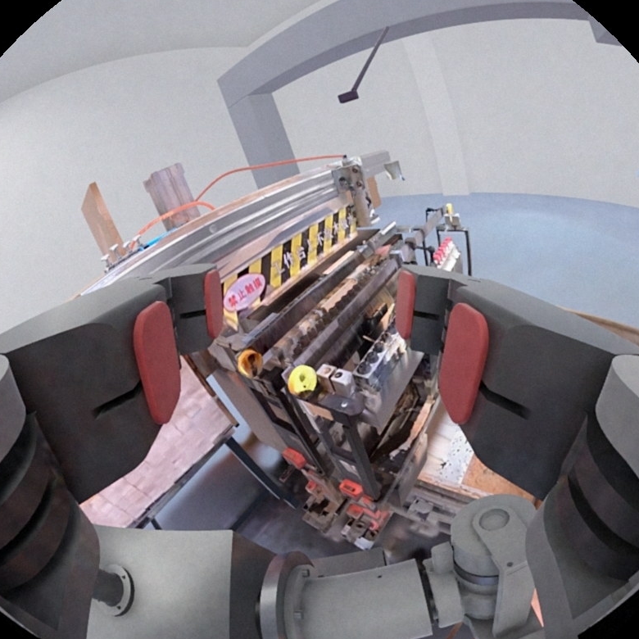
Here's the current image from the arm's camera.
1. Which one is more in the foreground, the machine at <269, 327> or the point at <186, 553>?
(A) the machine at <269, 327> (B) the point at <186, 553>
(B)
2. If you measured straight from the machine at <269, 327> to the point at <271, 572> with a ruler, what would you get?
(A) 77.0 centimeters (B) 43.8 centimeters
(B)
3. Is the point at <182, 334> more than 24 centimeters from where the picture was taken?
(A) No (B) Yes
(A)
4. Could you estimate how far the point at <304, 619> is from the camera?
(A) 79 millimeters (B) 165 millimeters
(B)
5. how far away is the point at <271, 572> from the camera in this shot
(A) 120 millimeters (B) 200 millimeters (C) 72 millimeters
(B)
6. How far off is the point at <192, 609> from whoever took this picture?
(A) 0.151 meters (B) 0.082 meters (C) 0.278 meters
(A)
